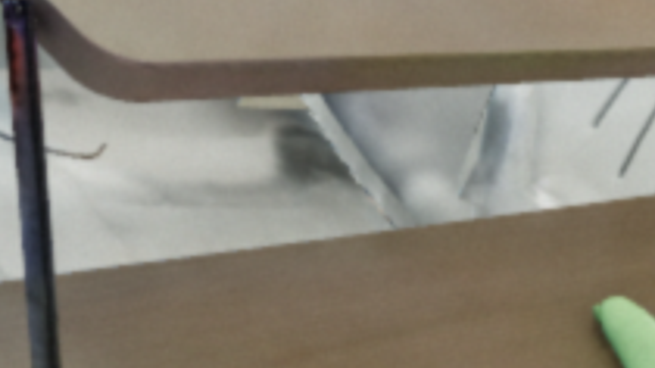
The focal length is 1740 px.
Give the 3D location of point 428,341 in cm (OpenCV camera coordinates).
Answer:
(4.1, 6.4, 70.8)

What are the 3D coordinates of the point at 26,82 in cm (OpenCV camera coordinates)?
(-9.5, -3.2, 55.2)

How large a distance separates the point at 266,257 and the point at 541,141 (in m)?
0.659

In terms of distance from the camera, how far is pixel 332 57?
0.590m

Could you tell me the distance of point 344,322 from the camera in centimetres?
69.6

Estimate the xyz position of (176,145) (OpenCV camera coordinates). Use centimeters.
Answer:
(-19.0, -4.9, 219.6)

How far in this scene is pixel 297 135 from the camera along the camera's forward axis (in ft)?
7.676

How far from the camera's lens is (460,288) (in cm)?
75.3

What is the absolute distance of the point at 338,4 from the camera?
2.065 ft

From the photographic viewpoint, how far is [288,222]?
7.037ft

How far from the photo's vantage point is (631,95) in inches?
52.14

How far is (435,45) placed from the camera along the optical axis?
0.631 meters

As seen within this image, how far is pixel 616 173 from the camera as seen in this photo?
134.8 centimetres
